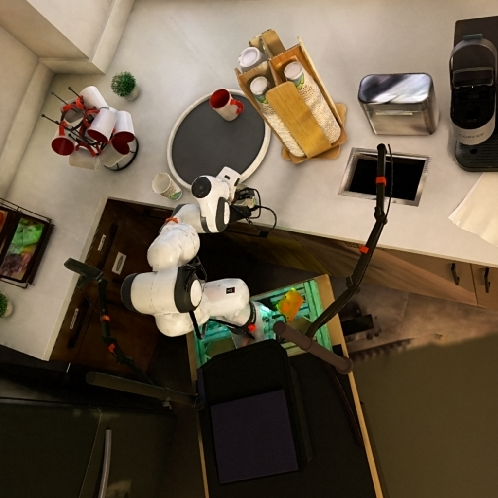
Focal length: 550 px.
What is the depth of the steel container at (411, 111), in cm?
181.2
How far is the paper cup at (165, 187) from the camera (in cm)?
228.9
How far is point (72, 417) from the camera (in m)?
2.139
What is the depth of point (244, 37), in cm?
238.9
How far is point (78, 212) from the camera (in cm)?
247.1
